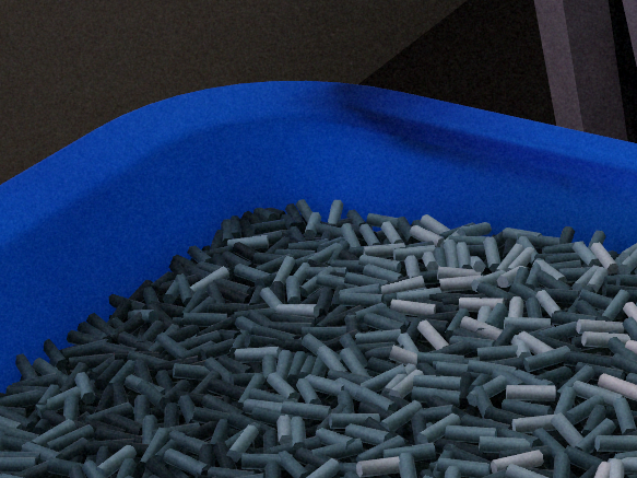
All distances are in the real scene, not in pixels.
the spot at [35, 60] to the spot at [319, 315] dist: 145cm
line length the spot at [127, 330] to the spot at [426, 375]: 7cm
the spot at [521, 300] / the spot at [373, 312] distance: 3cm
